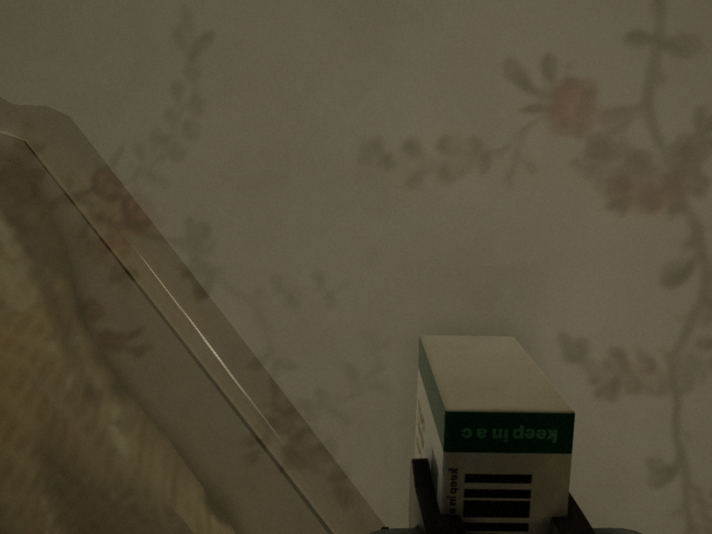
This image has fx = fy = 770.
### does the point at (462, 364) sit closer to the lens than the point at (572, 524) does
no

### Where along the depth axis is the small white box seen at (509, 482), counting from the camera? I need it in cm.
13.8 centimetres

### Need depth of the point at (529, 447) from the camera. I need it in cm.
13.6 centimetres

